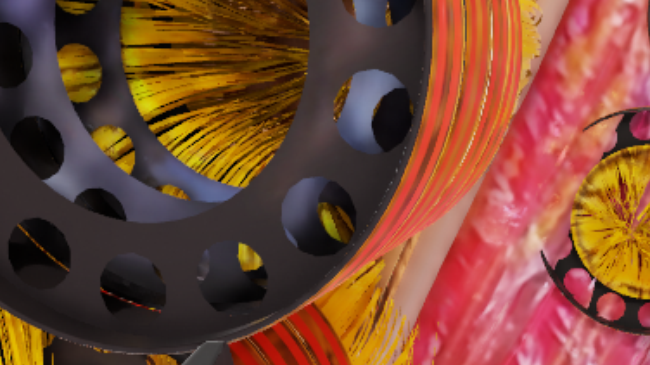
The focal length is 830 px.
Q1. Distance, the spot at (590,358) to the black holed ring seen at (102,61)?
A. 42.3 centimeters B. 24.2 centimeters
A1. A

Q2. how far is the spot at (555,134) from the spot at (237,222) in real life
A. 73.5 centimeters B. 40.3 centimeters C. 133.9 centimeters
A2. B

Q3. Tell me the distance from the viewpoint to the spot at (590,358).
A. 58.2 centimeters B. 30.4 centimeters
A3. A

